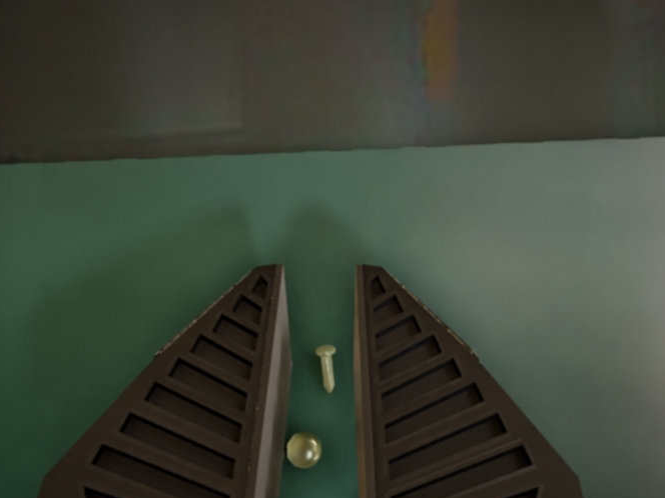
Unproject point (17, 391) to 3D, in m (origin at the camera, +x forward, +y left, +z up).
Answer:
(0.130, 0.068, -0.031)

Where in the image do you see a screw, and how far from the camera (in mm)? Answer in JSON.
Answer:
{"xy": [327, 349], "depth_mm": 125}

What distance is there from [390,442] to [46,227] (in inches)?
3.60

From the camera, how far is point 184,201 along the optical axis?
12.8 centimetres

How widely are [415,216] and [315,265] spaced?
0.078 feet

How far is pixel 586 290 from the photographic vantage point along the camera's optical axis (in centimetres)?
12.8

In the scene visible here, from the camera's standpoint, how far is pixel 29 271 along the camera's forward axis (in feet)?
0.424

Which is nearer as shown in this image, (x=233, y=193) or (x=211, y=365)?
(x=211, y=365)

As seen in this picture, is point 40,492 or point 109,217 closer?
point 40,492

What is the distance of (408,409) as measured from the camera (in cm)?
7.8

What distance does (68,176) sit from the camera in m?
0.129

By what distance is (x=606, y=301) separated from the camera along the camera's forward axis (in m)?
0.128

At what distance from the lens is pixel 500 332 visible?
128 millimetres

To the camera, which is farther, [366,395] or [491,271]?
[491,271]

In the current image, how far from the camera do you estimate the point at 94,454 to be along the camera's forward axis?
7.4 centimetres

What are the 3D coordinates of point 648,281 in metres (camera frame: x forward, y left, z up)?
(0.128, -0.068, -0.007)

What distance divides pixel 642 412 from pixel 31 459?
0.133 meters

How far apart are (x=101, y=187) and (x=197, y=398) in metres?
0.067
